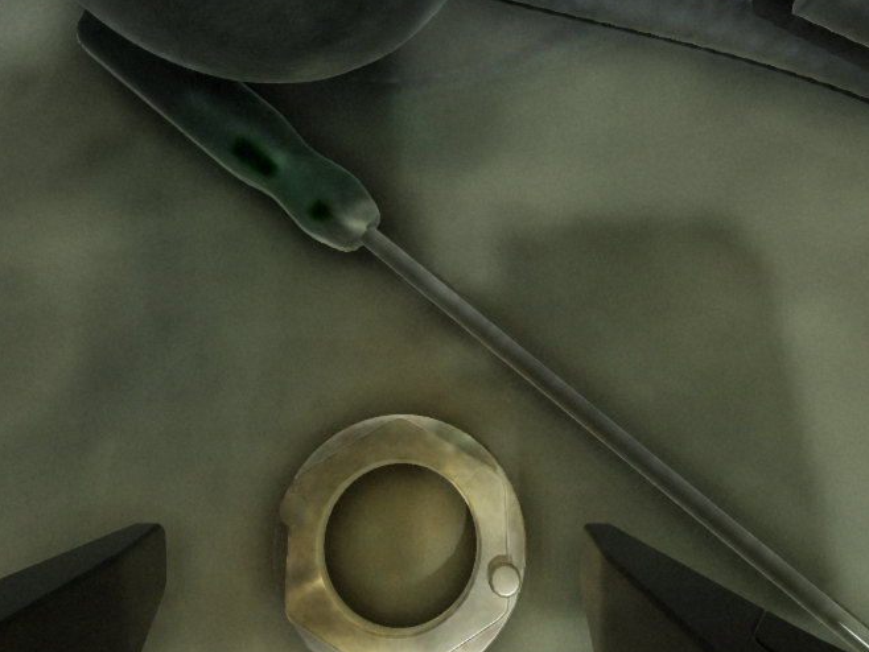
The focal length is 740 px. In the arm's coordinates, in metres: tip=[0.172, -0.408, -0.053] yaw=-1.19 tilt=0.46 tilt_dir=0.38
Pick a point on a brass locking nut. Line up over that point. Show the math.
Brass locking nut: pixel (425, 644)
Spot straight below the gripper: (385, 553)
Gap right in the image ≈ 0.007 m
Gap up in the image ≈ -0.014 m
Image right, in the arm's axes = (cos(yaw), sin(yaw)) = (cos(-1.19), sin(-1.19)) = (0.372, -0.928)
Image up, in the arm's axes = (-sin(yaw), cos(yaw)) = (0.928, 0.372)
Move = gap right × image right + gap up × image up = 0.007 × (0.372, -0.928) + (-0.014) × (0.928, 0.372) = (-0.010, -0.012) m
Goal = tip + move = (0.172, -0.408) + (-0.010, -0.012) = (0.162, -0.420) m
Length of the move = √((-0.010)² + (-0.012)²) = 0.016 m
Lined up to begin with (within 0.02 m)? 0.016 < 0.02, so yes
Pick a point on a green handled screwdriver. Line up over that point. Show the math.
Green handled screwdriver: pixel (267, 159)
Spot straight below the gripper: (385, 553)
Gap right in the image ≈ -0.025 m
Gap up in the image ≈ 0.075 m
Image right, in the arm's axes = (cos(yaw), sin(yaw)) = (cos(-1.19), sin(-1.19)) = (0.372, -0.928)
Image up, in the arm's axes = (-sin(yaw), cos(yaw)) = (0.928, 0.372)
Move = gap right × image right + gap up × image up = -0.025 × (0.372, -0.928) + 0.075 × (0.928, 0.372) = (0.060, 0.051) m
Goal = tip + move = (0.172, -0.408) + (0.060, 0.051) = (0.232, -0.357) m
Length of the move = √(0.060² + 0.051²) = 0.079 m
Lined up to begin with (within 0.02 m)? 0.079 ≥ 0.02, so no
